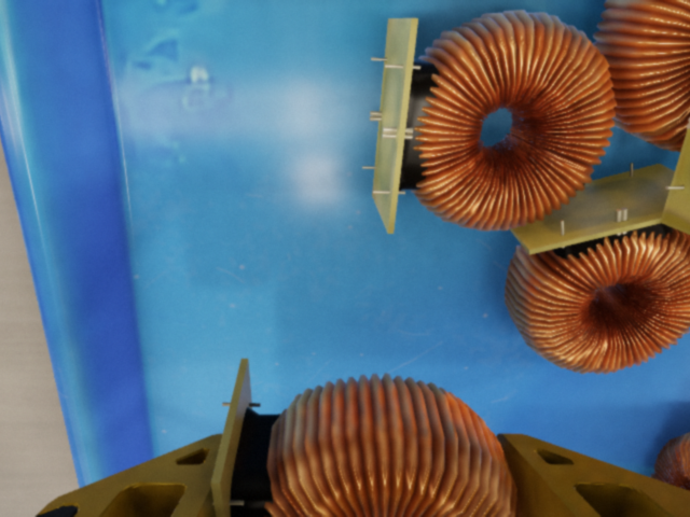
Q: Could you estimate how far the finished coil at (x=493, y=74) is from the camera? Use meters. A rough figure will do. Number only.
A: 0.11
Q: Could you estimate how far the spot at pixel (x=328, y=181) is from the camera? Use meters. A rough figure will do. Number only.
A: 0.15
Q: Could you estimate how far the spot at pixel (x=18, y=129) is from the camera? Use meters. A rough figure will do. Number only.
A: 0.12
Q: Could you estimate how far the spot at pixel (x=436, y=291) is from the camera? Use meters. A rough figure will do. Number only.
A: 0.17
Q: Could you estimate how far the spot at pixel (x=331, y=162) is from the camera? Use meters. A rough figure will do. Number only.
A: 0.15
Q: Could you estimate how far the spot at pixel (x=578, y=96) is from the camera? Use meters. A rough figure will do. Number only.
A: 0.12
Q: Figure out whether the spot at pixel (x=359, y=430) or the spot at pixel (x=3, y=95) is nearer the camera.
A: spot at pixel (x=359, y=430)
